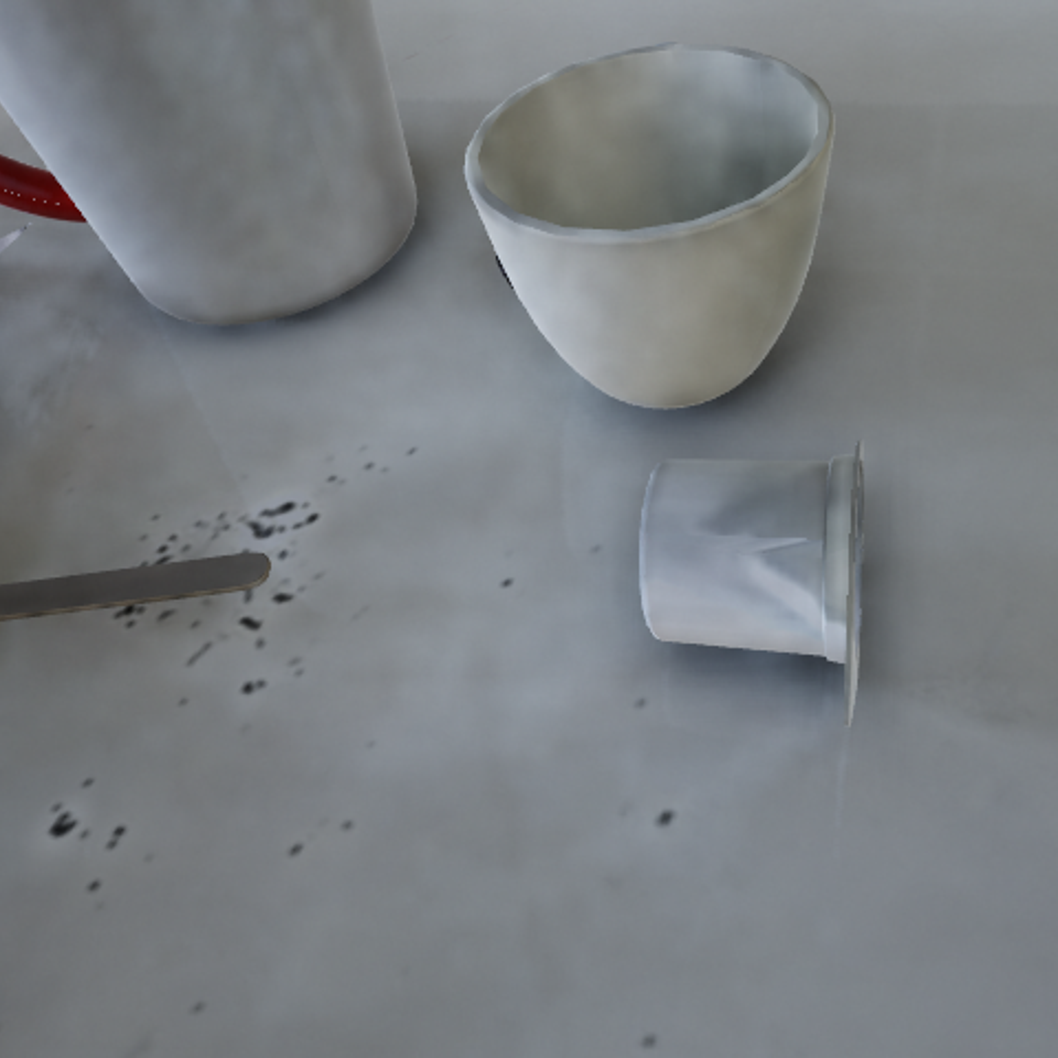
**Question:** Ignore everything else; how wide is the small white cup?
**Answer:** 58 millimeters

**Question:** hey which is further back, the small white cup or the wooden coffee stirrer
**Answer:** the small white cup

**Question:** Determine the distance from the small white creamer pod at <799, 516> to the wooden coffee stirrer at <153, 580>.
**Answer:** 85 millimeters

